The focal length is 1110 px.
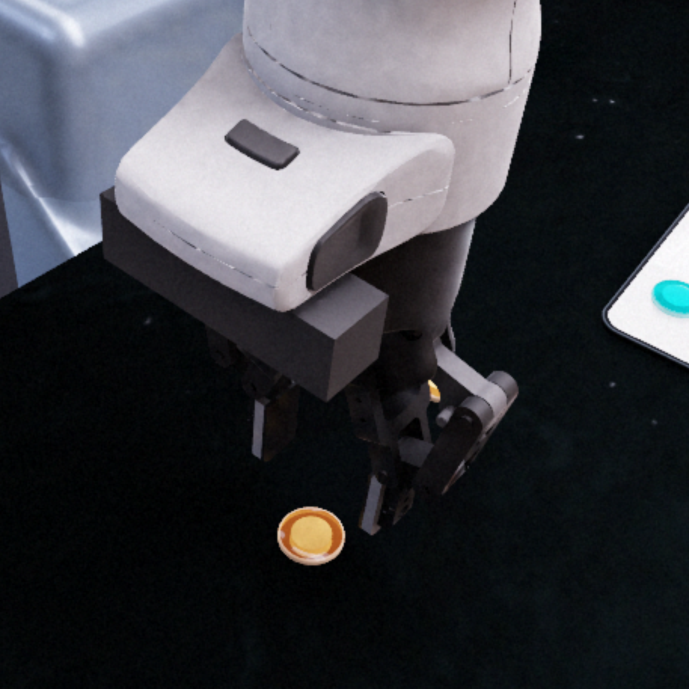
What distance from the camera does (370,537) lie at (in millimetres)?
497

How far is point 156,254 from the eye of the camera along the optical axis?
332mm

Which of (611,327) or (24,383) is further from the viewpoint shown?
(611,327)

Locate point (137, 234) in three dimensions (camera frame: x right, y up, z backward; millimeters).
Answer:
(-62, 33, -332)

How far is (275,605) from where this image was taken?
1.535ft

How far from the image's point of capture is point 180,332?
0.583 m

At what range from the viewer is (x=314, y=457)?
528 mm

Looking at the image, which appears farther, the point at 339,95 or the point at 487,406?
the point at 487,406

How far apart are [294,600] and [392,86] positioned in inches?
9.87

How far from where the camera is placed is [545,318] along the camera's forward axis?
2.014ft

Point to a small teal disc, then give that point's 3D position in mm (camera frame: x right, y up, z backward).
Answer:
[685, 302], at (190, 24, -615)

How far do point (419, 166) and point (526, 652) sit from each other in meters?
0.241

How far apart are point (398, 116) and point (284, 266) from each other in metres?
0.054

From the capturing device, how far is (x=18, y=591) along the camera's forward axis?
46.3cm

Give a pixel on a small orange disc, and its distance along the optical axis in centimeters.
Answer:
[302,542], 48.5 centimeters

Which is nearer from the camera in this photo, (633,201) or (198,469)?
(198,469)

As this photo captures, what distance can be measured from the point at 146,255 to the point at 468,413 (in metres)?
0.123

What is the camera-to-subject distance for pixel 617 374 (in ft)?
1.923

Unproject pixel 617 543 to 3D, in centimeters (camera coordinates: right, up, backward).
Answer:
(12.5, -9.1, -50.5)
